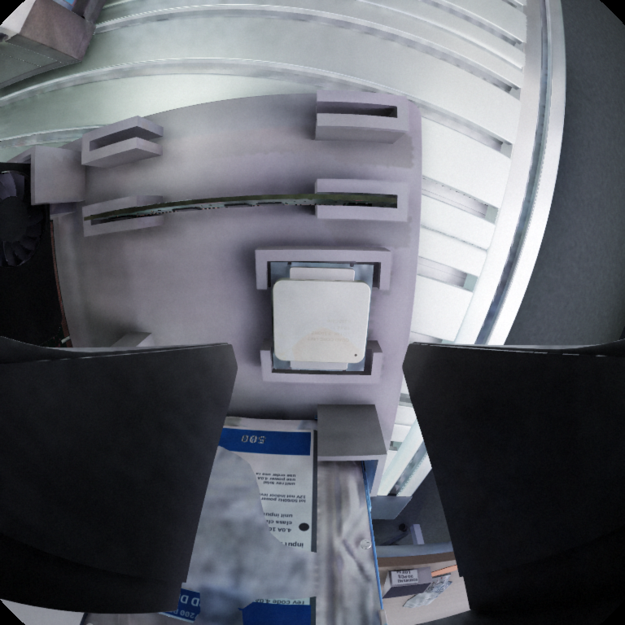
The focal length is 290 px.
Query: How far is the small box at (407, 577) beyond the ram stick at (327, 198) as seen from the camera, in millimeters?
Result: 299 mm.
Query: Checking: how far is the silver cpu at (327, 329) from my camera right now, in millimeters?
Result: 130 mm.
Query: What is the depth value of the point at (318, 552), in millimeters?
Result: 83 mm.
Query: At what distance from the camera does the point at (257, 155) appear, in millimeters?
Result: 118 mm.
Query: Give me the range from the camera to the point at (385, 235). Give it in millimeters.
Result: 130 mm.
